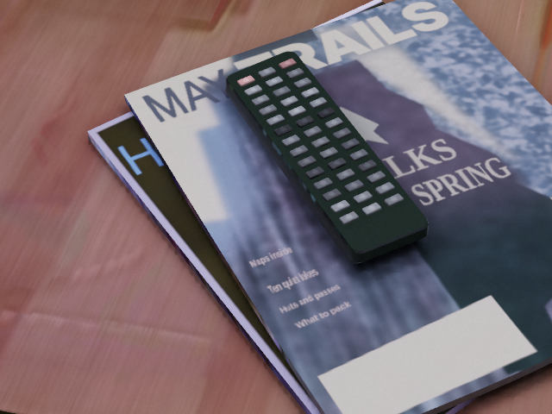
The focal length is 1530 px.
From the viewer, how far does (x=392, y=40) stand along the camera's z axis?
893 millimetres

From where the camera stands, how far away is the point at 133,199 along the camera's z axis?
81.8 cm

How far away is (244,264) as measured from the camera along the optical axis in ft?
2.509

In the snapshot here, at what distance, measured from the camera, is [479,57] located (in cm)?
87.9

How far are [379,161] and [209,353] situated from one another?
0.138 m

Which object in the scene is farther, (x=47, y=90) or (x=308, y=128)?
(x=47, y=90)

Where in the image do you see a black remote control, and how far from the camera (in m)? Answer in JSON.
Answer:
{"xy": [263, 89], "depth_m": 0.837}

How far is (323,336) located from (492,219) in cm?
11.7

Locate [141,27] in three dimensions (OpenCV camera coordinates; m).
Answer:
(-0.081, -0.109, 0.929)

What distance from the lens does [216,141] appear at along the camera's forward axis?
0.834 m

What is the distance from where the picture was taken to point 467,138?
0.828 metres

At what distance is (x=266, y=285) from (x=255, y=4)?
0.249 m

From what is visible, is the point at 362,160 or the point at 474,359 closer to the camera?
the point at 474,359

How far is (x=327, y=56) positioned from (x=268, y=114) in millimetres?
81

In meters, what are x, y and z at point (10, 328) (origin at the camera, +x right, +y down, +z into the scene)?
(-0.130, 0.060, 0.753)

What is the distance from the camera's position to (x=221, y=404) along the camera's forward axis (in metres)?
0.714

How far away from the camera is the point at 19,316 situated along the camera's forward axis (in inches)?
29.88

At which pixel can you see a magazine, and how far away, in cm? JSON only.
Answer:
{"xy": [165, 201], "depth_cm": 80.7}

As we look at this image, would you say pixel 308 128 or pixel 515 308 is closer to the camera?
pixel 515 308
